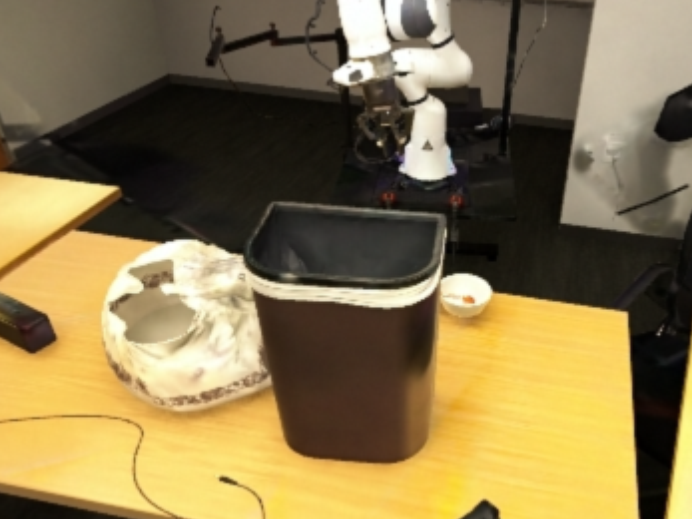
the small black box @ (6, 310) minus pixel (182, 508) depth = 0.38 meters
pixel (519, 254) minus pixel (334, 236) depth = 1.90 meters
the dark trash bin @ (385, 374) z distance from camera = 0.98 meters
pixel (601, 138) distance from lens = 2.81 meters
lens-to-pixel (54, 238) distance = 1.89 meters
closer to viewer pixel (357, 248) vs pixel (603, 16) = pixel (357, 248)
